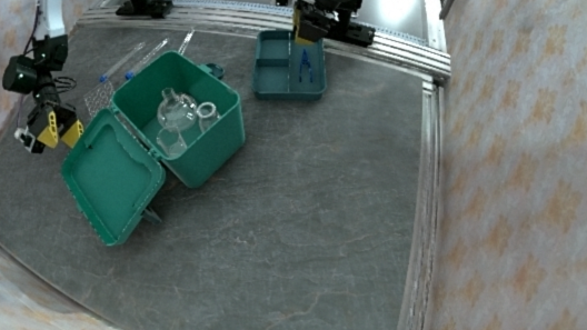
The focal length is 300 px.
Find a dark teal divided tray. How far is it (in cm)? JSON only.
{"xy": [285, 57], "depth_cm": 65.7}
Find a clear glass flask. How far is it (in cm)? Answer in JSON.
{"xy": [175, 107], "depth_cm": 50.8}
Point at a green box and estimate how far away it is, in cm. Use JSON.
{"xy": [96, 161], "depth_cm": 43.6}
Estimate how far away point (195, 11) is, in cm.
73.1
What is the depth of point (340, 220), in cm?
50.5
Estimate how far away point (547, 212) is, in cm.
26.4
